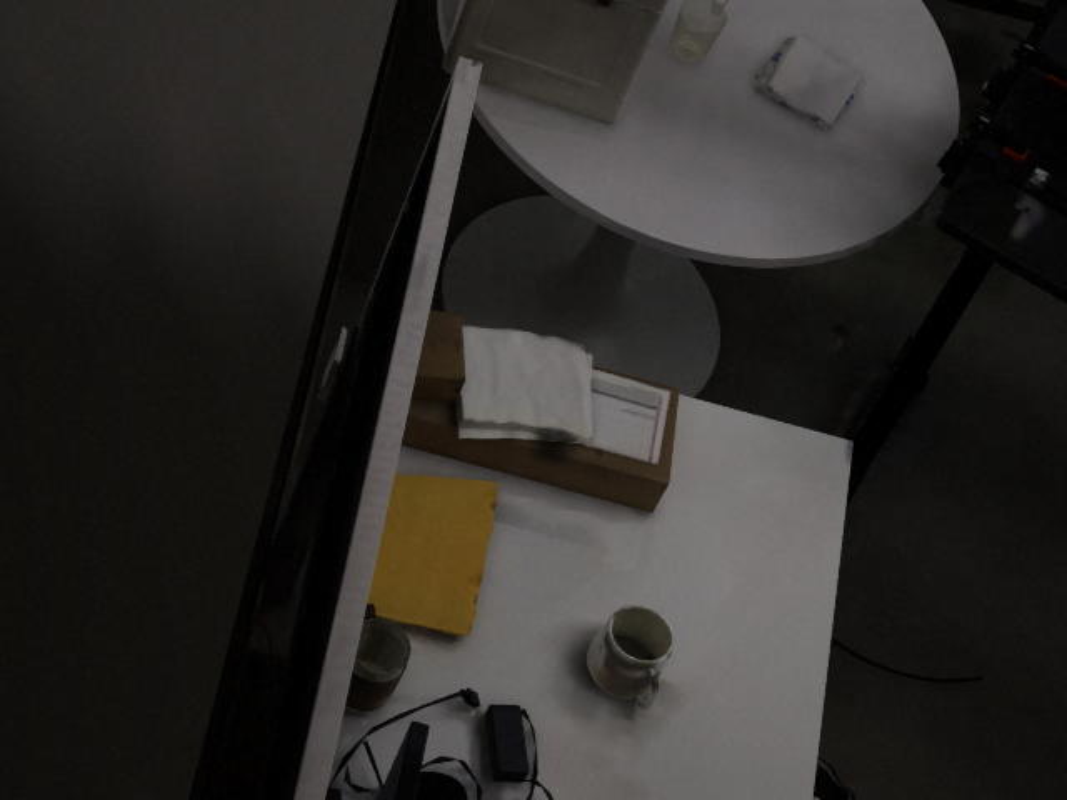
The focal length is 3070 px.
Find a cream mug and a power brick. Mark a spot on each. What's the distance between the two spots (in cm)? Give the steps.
Cream mug: pixel (646, 647), depth ≈ 437.8 cm
Power brick: pixel (504, 765), depth ≈ 417.6 cm
Offset in the image plane ≈ 24.7 cm
Depth offset = 437.8 - 417.6 = 20.2 cm
Straight-line distance = √(offset in the image plane² + depth offset²) = √(24.7² + 20.2²) = 31.9 cm
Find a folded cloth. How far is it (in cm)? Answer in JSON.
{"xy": [557, 409], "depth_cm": 447.8}
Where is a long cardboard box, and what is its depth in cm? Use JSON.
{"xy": [631, 469], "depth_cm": 447.2}
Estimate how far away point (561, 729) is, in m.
4.272
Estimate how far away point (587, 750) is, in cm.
426.3
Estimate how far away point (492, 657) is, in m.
4.311
